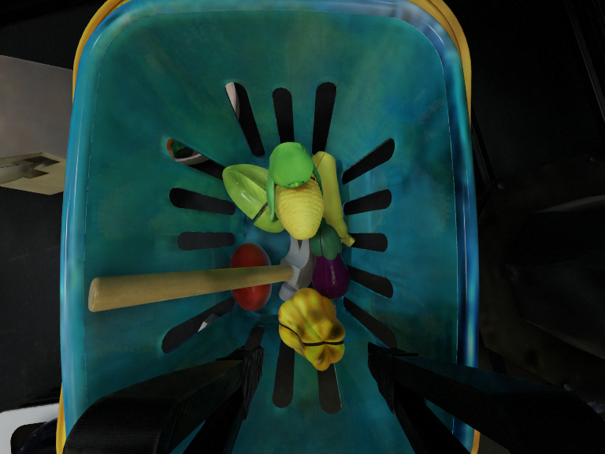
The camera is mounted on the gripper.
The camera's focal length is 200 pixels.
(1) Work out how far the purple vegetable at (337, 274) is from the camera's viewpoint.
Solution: 17.0 centimeters
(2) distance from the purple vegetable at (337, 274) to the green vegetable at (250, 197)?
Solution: 10.3 centimeters
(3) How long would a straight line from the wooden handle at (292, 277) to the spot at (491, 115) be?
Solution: 28.7 centimeters
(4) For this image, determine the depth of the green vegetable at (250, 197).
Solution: 17.8 centimeters
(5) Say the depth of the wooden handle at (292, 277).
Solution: 18.0 centimeters
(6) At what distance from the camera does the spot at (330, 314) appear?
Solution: 15.3 centimeters
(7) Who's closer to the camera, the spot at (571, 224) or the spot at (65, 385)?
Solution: The spot at (65, 385)
